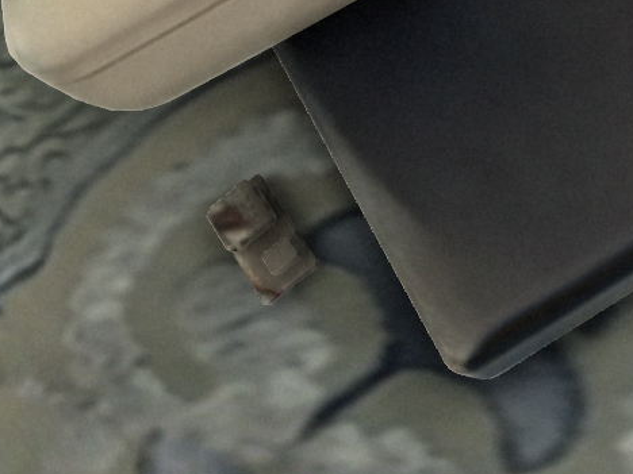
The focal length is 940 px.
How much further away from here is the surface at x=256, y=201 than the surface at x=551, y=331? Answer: 0.027 metres
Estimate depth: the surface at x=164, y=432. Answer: 0.145 metres
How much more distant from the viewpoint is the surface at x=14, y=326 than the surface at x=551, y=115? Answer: 0.040 metres
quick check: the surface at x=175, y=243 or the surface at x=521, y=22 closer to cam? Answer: The surface at x=521, y=22
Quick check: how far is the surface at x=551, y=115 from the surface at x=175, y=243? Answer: 0.065 metres
